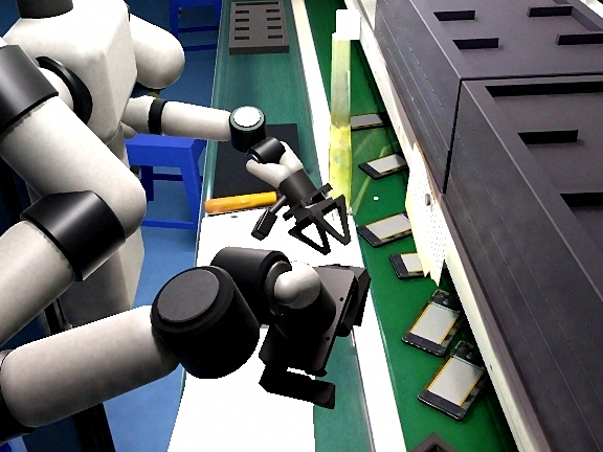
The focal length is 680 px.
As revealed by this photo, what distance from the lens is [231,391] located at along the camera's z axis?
3.552ft

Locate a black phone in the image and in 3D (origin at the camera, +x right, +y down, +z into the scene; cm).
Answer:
(441,311), at (25.5, 15.6, 125.2)

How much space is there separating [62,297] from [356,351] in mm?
515

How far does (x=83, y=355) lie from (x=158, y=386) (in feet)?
5.429

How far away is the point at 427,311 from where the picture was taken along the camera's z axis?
4.106 feet

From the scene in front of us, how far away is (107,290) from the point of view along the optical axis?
2.839 ft

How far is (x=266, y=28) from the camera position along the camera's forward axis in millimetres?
2427

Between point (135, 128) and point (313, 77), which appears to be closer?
point (135, 128)

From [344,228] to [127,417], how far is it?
3.814 feet

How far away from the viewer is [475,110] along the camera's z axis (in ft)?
2.034

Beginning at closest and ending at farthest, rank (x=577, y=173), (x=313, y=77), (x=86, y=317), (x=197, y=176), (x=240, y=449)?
(x=577, y=173) → (x=86, y=317) → (x=240, y=449) → (x=313, y=77) → (x=197, y=176)

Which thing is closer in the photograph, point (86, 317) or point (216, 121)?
point (86, 317)

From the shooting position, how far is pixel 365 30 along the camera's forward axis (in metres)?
1.201

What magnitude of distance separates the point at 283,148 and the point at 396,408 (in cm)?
46.4

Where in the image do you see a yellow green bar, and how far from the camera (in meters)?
[341, 178], 1.439 meters

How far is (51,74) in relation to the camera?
0.665m

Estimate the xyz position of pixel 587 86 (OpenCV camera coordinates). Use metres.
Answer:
(0.270, -0.132, 0.654)

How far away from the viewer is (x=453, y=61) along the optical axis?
0.697 meters

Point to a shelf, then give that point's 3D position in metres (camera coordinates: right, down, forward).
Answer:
[506,382], at (0.166, 0.127, 0.561)

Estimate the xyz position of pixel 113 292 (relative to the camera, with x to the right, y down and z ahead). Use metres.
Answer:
(-0.245, 0.087, 0.870)
